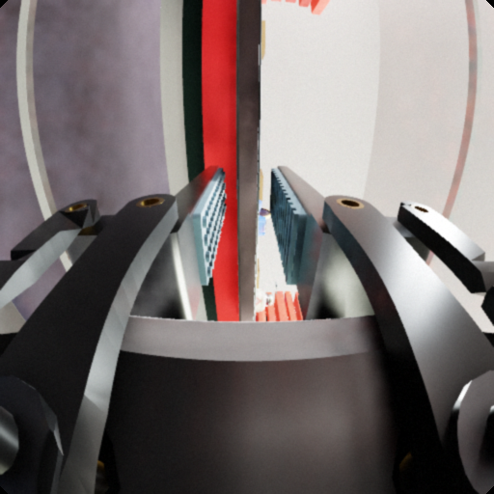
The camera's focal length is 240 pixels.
Q1. how far in front of the tool tip is the spot at <178, 4>, along the approach
(in millimeters) Number only.
A1. 148

Q2. Which way must you shift to be aligned with the spot at <178, 4>: left or right?
A2. left

Q3. sideways offset the spot at <232, 61> vs gripper
(in millimeters)
A3. left 9

Q4. How far does the spot at <233, 230> sit from the gripper fingertips, in millimeters? Number only.
A4. 49

Q5. How far in front of the end effector tip, along its axis, is the spot at <232, 61>, in millimeters? Number only.
A5. 29

Q6. how far up or down should you move the gripper, in its own frame, to line up on the spot at <178, 4>, in millimeters?
A6. up 180

